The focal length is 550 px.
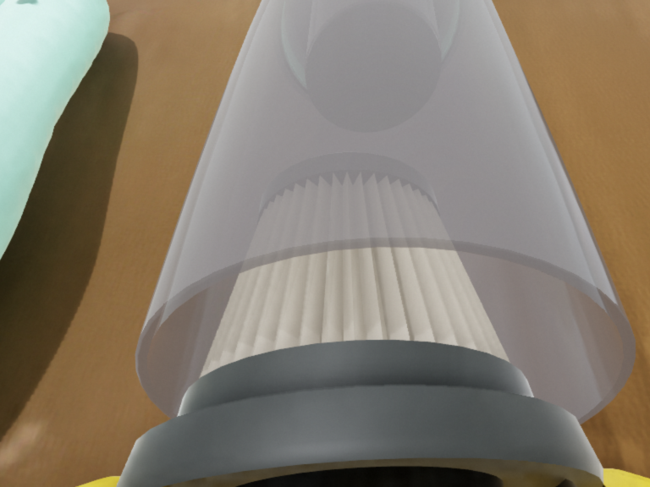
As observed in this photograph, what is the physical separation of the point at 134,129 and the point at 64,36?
3.8cm

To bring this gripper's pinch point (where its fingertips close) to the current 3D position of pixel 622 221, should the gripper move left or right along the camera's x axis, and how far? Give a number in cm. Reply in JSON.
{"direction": "right", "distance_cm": 8.4}

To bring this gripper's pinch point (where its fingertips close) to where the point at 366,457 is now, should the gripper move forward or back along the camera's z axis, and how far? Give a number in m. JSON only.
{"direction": "back", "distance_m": 0.035}

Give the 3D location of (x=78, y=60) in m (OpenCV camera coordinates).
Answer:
(-0.085, -0.063, 0.197)

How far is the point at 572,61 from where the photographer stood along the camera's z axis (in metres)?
0.212

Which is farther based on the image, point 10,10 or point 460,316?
point 10,10

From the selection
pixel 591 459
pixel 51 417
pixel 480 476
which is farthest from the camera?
pixel 51 417

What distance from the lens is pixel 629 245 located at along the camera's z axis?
0.509 feet

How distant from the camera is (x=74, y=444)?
5.47 inches

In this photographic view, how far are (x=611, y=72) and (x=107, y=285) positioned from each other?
19.5cm

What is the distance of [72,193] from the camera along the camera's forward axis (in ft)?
0.642

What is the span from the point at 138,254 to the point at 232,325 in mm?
100

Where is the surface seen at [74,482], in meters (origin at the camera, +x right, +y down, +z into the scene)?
(-0.058, 0.056, 0.133)

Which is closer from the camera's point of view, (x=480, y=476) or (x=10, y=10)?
(x=480, y=476)

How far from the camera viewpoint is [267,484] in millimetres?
100

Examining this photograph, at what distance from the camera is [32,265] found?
17.7 centimetres

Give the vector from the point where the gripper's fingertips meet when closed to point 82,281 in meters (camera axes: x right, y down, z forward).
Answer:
(-0.078, -0.031, 0.081)

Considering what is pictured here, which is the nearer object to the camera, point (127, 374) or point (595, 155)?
point (127, 374)

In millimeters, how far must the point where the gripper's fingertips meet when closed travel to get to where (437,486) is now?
18

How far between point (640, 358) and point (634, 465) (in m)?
0.027

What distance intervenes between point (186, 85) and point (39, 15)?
56 millimetres

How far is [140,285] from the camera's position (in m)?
0.167

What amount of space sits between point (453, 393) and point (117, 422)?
10.7cm

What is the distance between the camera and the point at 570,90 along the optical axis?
20.1 cm

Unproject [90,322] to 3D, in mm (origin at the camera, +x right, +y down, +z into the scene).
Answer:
(-66, 22, 161)

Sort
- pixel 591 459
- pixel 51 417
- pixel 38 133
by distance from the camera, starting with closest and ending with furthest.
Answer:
1. pixel 591 459
2. pixel 51 417
3. pixel 38 133

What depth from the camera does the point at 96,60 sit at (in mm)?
247
